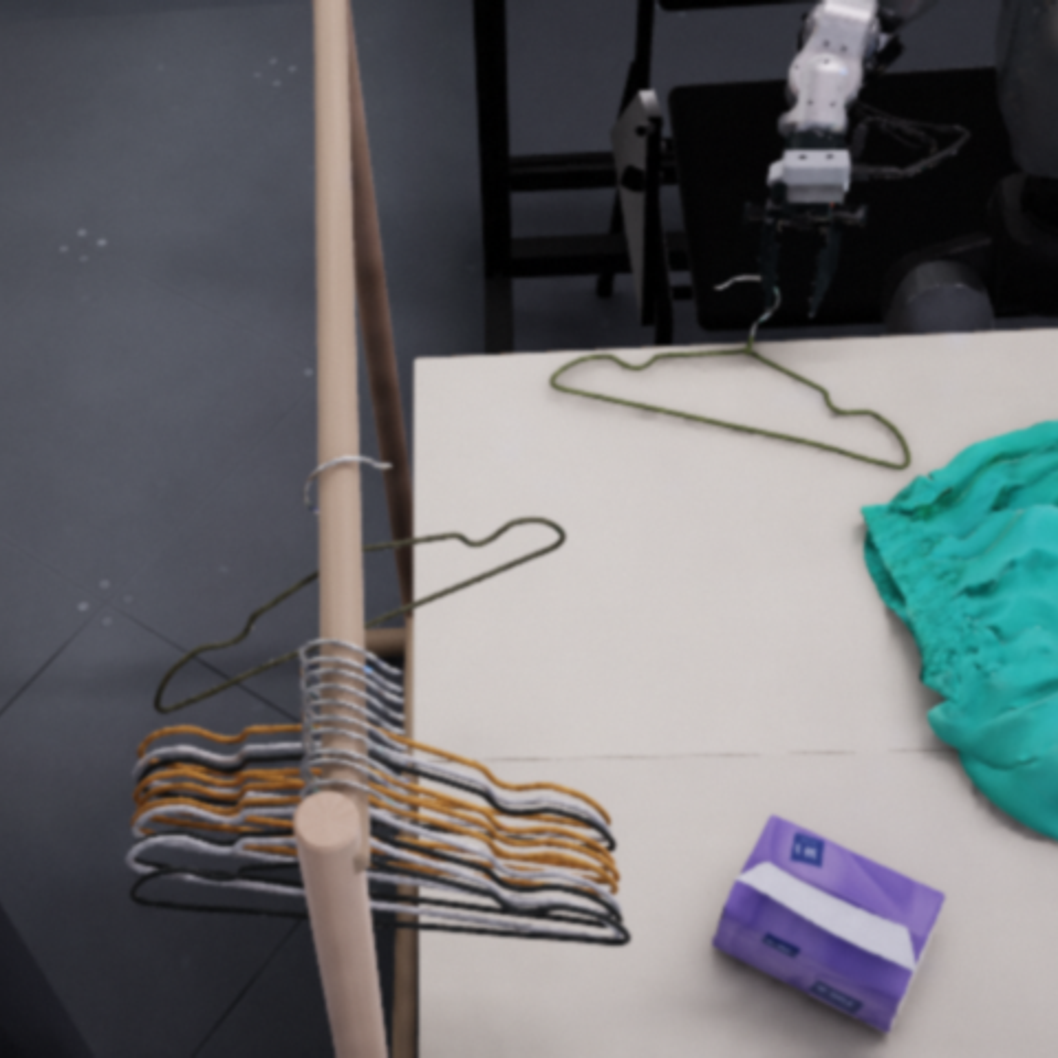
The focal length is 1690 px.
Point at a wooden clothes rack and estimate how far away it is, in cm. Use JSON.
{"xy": [342, 210], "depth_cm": 111.9}
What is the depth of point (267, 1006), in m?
1.95
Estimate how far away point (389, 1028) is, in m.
1.92
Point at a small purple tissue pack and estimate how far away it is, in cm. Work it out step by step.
Pixel: (832, 904)
Edges: (736, 880), (918, 965)
Size in pixels = sqrt((918 - 736)^2 + (965 - 880)^2) = 201 px
Actual size: about 12.3 cm
Depth = focal length * actual size / size in pixels = 1690 * 12.3 / 201 = 103.4 cm
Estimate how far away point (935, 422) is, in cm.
137.1
